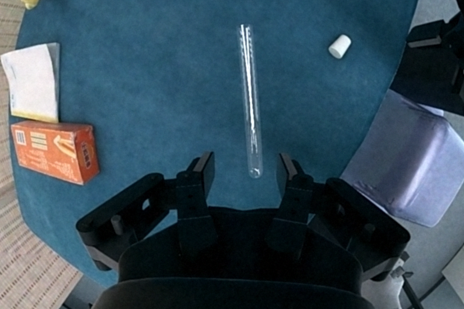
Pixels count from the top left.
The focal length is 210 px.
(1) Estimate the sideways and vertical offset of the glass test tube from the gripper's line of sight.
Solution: Adjust 6 millimeters right and 26 millimeters up.
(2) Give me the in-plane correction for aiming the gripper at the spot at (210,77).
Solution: The move is 47 millimeters left and 64 millimeters up.
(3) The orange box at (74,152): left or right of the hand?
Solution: For the orange box at (74,152), it's left.
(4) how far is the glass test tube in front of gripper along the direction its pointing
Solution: Approx. 103 millimeters.
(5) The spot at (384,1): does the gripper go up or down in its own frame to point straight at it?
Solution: In gripper coordinates, the vertical direction toward the spot at (384,1) is up.
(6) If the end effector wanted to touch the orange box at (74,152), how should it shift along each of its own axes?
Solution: Measured from the fingertips in the tool frame, the orange box at (74,152) lies 253 millimeters left, 30 millimeters down and 72 millimeters forward.
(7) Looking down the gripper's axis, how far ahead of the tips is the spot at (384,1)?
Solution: About 123 millimeters along the axis.
